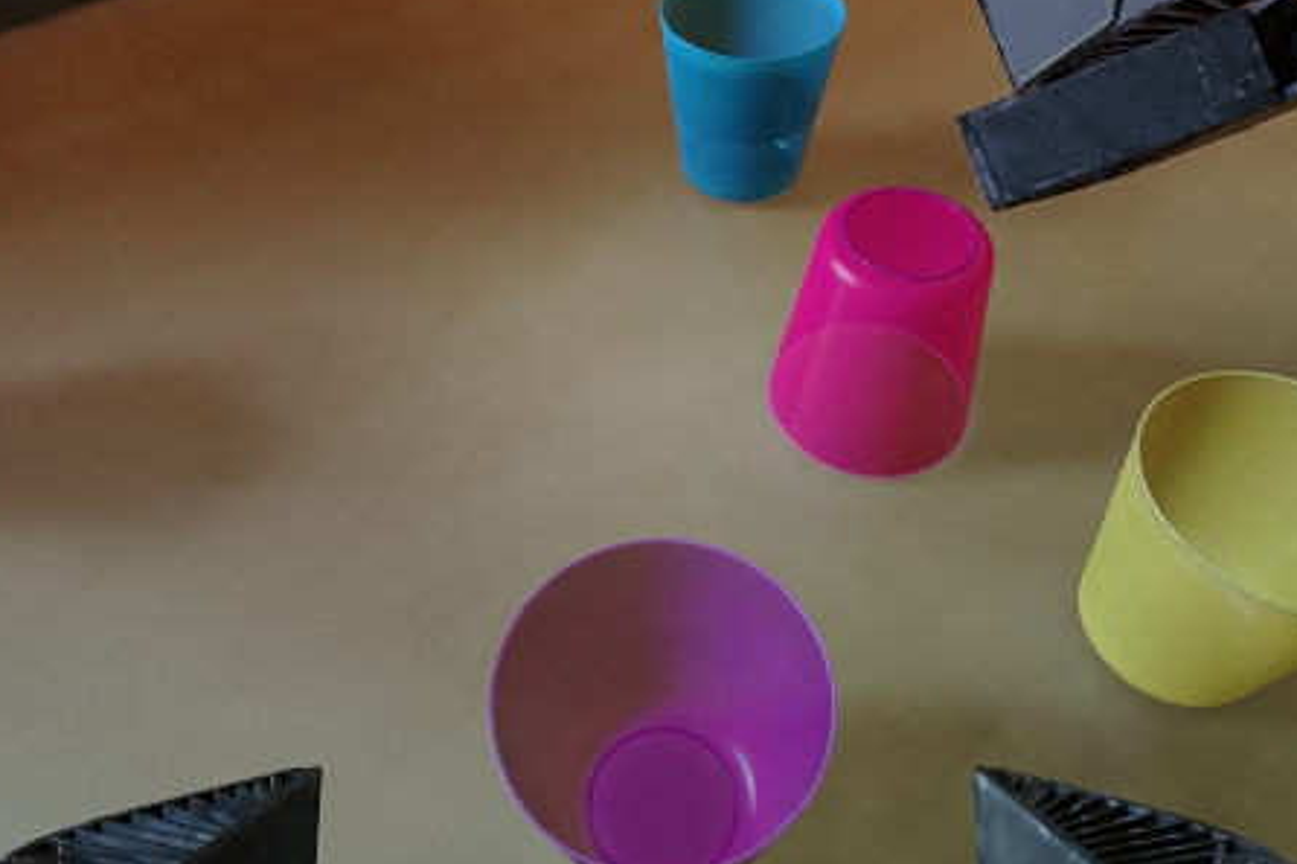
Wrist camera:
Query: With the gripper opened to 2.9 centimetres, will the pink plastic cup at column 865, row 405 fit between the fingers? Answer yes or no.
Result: No.
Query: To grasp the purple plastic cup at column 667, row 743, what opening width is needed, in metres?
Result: 0.086 metres.
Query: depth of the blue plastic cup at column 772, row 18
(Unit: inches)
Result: 17.4 inches.
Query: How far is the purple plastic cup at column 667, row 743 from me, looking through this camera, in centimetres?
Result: 29.1 centimetres.
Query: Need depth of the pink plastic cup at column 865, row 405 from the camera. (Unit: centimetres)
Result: 33.0 centimetres.
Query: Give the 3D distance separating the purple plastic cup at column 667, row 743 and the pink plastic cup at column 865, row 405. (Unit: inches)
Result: 5.0 inches.
